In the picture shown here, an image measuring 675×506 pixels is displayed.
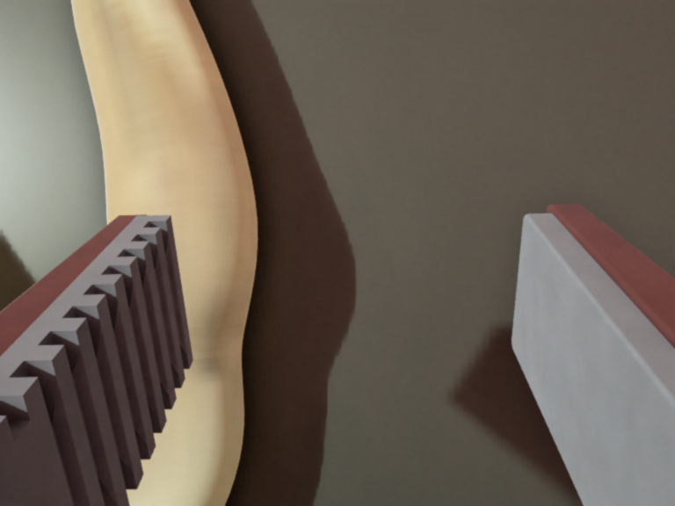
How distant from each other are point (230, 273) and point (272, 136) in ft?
0.115

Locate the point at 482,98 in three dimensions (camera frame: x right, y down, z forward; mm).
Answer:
(29, -31, 120)

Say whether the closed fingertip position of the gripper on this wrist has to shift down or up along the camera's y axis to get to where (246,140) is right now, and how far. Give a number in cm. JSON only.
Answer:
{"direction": "up", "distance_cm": 2.7}

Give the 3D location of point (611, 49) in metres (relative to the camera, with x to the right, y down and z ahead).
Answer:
(0.054, -0.040, 0.118)

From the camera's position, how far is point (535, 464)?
0.114 meters

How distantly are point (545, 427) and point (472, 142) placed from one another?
0.057 meters

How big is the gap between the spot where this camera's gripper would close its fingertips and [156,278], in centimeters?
2.3

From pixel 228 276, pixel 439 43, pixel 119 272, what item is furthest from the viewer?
pixel 439 43

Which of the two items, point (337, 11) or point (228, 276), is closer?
point (228, 276)

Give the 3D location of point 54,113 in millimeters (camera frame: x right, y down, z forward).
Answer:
(-60, -30, 127)

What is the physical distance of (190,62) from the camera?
108mm

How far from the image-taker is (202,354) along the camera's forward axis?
10.1cm

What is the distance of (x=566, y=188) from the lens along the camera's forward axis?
0.117m

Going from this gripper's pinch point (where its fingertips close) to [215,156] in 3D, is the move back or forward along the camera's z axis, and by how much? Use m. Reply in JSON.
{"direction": "forward", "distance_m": 0.031}

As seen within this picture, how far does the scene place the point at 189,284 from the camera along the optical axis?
10.0cm

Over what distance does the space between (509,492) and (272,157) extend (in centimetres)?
8.0

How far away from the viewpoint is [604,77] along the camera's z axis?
11.8 cm

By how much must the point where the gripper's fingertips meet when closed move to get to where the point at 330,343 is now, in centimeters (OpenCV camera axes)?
(-0.3, 1.4, 4.5)

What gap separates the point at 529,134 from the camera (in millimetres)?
118

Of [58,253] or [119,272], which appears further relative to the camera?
[58,253]

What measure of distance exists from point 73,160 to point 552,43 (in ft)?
0.332

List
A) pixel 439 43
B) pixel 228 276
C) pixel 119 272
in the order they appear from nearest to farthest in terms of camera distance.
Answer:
pixel 119 272, pixel 228 276, pixel 439 43

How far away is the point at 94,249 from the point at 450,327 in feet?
0.244

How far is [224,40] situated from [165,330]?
0.256 ft

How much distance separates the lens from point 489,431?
0.115 meters

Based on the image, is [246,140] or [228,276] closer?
[228,276]

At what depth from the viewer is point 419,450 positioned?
11.6 centimetres
